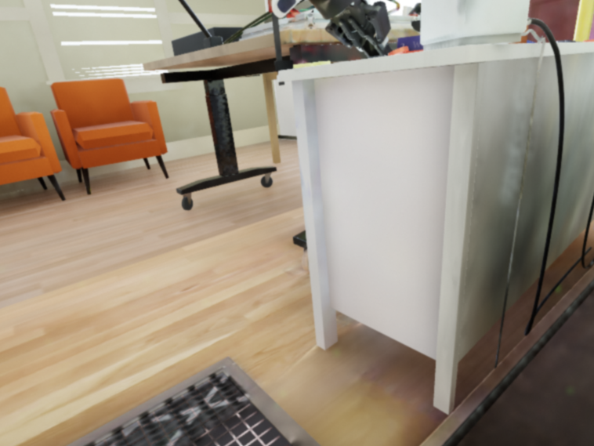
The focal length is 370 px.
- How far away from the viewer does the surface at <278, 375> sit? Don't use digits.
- Eighty-two centimetres.
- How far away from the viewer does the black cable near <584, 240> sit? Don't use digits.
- Ninety-five centimetres.
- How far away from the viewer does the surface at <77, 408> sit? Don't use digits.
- Seventy-nine centimetres.
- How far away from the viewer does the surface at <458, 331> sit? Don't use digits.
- Sixty-two centimetres.
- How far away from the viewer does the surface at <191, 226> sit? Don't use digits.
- One hundred eighty-three centimetres.
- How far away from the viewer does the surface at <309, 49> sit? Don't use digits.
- One hundred five centimetres.
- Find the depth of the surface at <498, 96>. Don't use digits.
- Fifty-three centimetres.
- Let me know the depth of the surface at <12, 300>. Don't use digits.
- One hundred twenty-eight centimetres.
